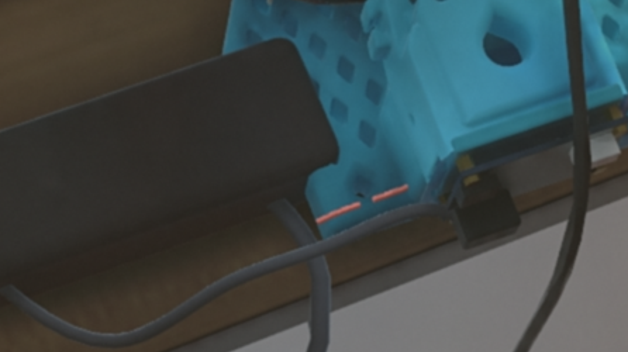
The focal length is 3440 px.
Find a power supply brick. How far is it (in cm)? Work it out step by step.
Position in the image: (273, 134)
Endpoints: (107, 94), (162, 251)
Size in the image = sqrt((162 - 107)^2 + (251 - 94)^2) = 166 px
Actual size: about 4.2 cm
Distance = focal length * actual size / size in the image = 3440 * 4.2 / 166 = 87.0 cm
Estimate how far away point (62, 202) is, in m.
0.823
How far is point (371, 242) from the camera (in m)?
0.859
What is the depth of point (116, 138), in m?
0.830
